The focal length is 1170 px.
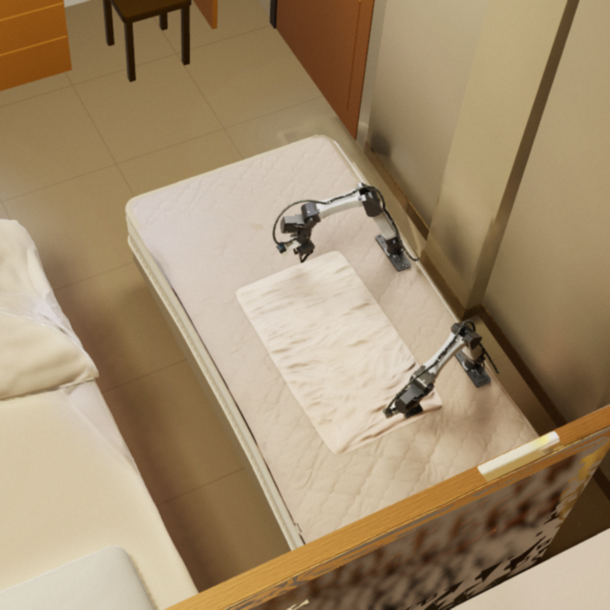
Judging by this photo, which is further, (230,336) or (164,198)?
(164,198)

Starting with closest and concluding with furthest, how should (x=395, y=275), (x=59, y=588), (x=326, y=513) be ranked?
(x=59, y=588)
(x=326, y=513)
(x=395, y=275)

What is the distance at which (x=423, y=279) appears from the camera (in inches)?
192.87

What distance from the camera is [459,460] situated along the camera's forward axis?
441.5 cm

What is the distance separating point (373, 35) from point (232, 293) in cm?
152.9

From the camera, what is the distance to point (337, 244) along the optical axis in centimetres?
494.8

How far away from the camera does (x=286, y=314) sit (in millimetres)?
4717

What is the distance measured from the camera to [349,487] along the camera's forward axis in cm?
431.4

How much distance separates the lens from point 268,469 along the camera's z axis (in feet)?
14.273

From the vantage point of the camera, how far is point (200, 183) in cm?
508.3

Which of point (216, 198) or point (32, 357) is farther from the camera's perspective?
point (216, 198)

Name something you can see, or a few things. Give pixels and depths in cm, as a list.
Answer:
- white cloth [328, 330]: 467.8 cm

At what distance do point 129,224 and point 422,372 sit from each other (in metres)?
1.578

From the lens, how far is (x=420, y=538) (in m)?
4.022

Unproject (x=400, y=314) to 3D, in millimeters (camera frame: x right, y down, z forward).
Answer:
(391, 41, 4768)

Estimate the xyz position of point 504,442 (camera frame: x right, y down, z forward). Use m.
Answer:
(0.766, 0.525, 4.474)

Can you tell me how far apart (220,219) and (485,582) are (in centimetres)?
185.6

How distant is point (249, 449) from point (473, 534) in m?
0.992
